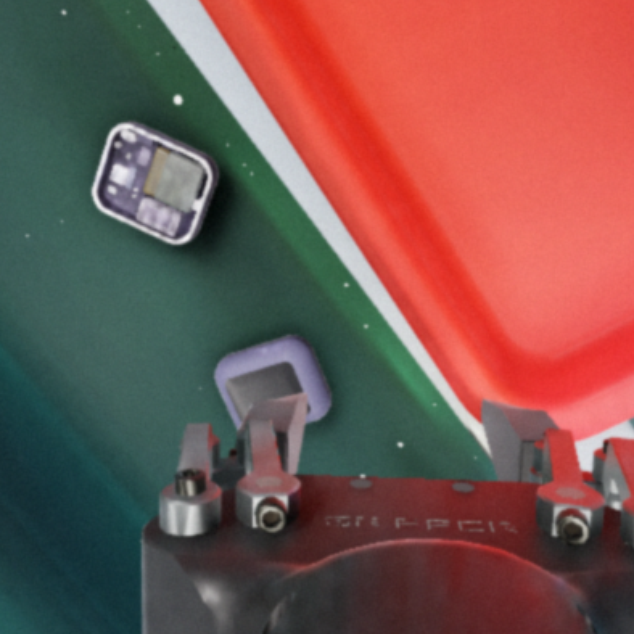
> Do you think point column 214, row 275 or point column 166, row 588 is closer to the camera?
Point column 166, row 588
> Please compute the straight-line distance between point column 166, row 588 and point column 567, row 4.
About 22.0cm
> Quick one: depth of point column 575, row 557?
About 11.1cm
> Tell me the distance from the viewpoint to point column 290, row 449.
About 18.1cm
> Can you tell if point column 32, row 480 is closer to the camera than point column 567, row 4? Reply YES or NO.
NO
